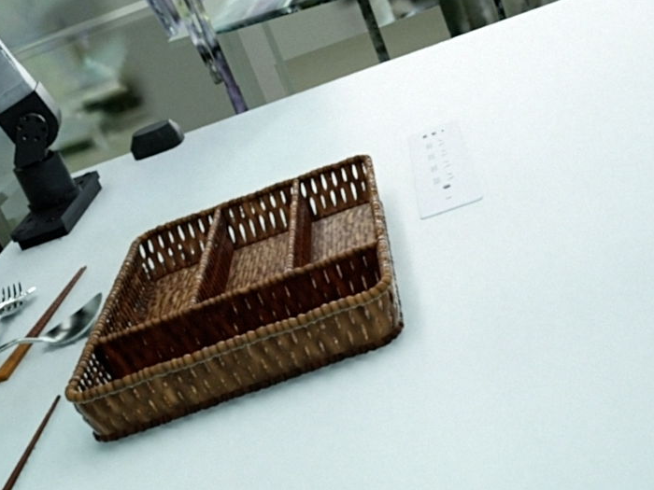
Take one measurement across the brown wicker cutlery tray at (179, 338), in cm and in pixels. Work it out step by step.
True size ≈ 24.6 cm
Opposite edges: (81, 352), (390, 243)
Size in the image = sqrt((390 - 81)^2 + (352 - 243)^2) = 328 px
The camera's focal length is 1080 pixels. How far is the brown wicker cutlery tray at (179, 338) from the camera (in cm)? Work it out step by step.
Distance from the camera = focal length * true size / size in the image = 1080 * 24.6 / 328 = 81.0 cm
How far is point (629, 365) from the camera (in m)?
0.625
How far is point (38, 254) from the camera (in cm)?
129.2
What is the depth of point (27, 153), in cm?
133.8
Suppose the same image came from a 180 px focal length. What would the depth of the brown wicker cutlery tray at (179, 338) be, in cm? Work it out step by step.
Distance from the camera = focal length * true size / size in the image = 180 * 24.6 / 328 = 13.5 cm
